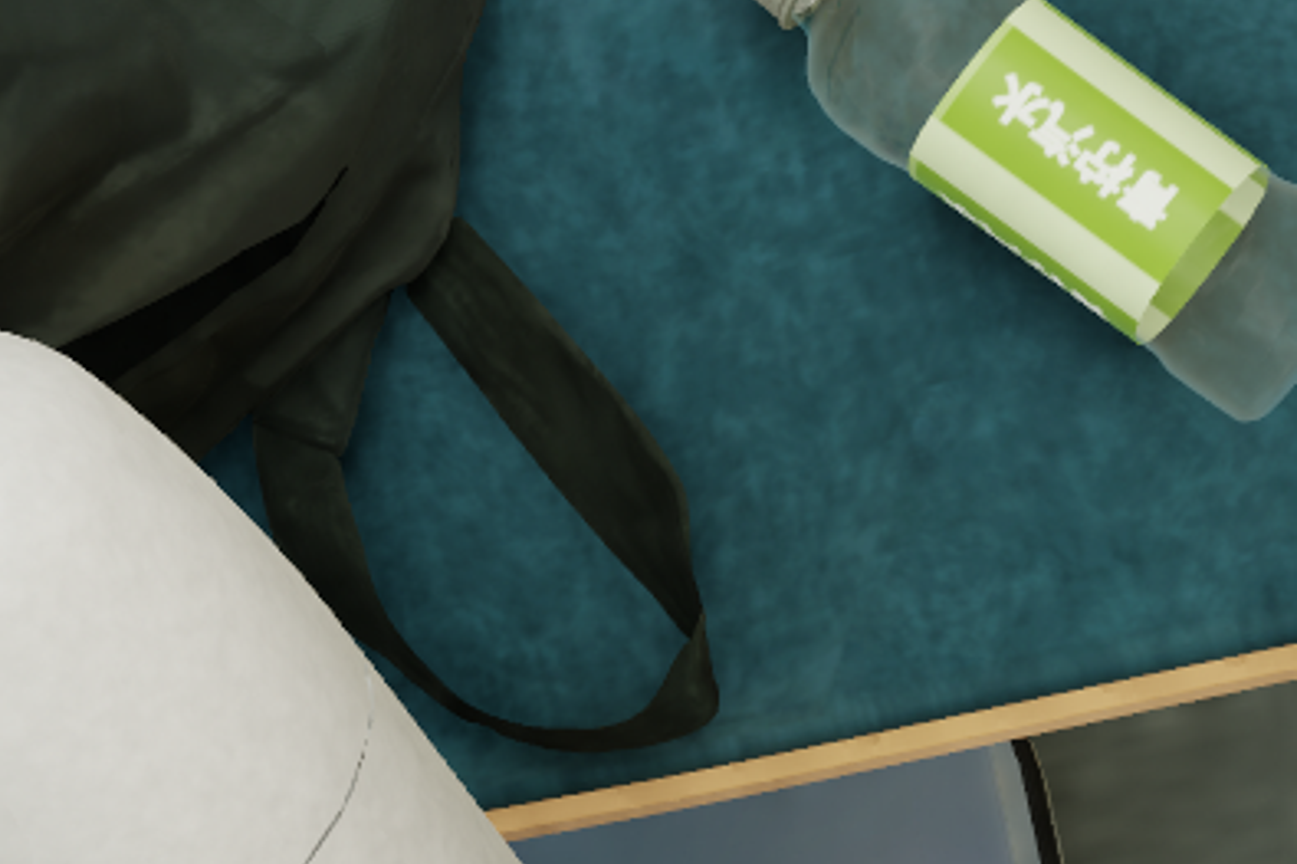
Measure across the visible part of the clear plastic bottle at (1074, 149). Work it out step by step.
Real size ≈ 5.3 cm
Edge pixels: (1005, 243), (1136, 68)
Size in the image = √((1136 − 1005)² + (243 − 68)²) = 219 px
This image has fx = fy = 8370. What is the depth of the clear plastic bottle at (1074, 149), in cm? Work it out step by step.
Depth = focal length × real size / size in the image = 8370 × 5.3 / 219 = 202.6 cm
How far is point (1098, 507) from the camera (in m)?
2.061
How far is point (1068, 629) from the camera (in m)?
2.057
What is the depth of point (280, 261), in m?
2.050
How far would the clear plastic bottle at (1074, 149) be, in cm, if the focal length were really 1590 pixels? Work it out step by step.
Depth = focal length × real size / size in the image = 1590 × 5.3 / 219 = 38.5 cm
